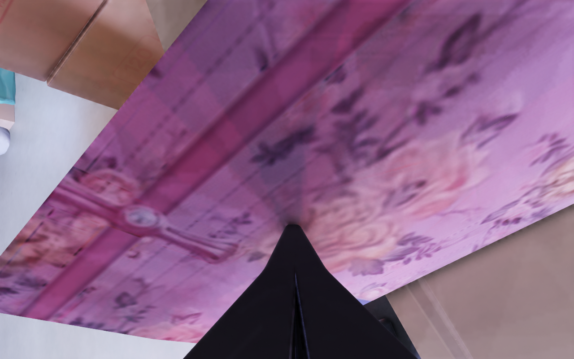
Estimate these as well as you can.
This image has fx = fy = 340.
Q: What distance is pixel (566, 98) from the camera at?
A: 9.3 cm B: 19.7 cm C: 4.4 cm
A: A
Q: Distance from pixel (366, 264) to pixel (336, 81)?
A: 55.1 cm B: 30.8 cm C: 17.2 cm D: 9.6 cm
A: D
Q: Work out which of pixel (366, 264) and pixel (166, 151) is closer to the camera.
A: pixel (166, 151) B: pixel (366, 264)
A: A
